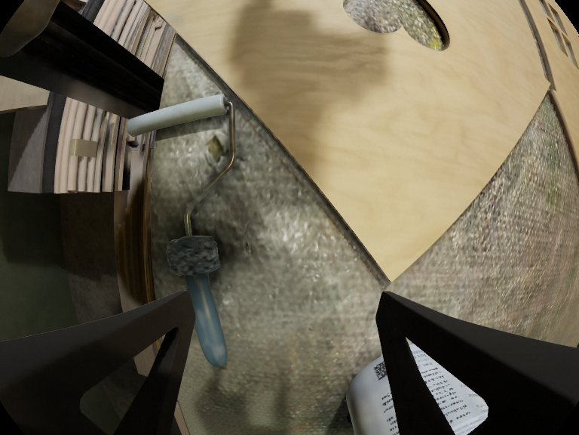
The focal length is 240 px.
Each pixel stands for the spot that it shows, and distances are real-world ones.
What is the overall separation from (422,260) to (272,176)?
180 mm

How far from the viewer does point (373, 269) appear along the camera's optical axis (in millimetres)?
225

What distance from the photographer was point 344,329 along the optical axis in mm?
233

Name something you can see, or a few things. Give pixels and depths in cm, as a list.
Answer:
- house shaped plywood panel [316,75]: 19.0 cm
- grey board [33,177]: 40.3 cm
- paint roller [186,260]: 19.4 cm

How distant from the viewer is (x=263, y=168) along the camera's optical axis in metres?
0.212

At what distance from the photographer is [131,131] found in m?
0.191

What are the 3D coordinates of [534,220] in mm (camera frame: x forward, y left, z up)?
(221, -372, -5)

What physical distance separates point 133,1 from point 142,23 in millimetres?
102

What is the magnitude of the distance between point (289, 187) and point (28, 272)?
5.290ft

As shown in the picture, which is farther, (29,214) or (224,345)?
(29,214)

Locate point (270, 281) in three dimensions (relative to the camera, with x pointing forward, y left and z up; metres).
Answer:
(0.225, 0.019, -0.062)

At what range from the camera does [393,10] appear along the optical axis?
18.8 centimetres

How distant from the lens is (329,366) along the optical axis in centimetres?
24.0

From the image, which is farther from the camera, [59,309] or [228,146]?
[59,309]

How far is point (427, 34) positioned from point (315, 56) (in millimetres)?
161

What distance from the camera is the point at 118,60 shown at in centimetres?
29.3

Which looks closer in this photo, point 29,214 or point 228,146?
point 228,146

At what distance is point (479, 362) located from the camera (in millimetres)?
29
